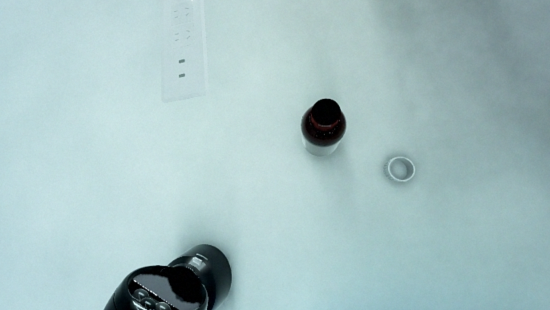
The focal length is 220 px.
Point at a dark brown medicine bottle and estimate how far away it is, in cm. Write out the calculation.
Pixel: (325, 115)
Edge pixels: (300, 127), (346, 127)
Span in pixels = 346 - 300 = 46 px
Actual span ≈ 4.5 cm
Depth = focal length · actual span / span in pixels = 220 · 4.5 / 46 = 21.5 cm
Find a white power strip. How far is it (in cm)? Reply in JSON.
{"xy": [188, 49], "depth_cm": 37.2}
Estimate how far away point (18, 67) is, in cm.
43.7
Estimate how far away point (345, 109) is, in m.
0.31
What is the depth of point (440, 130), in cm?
28.0
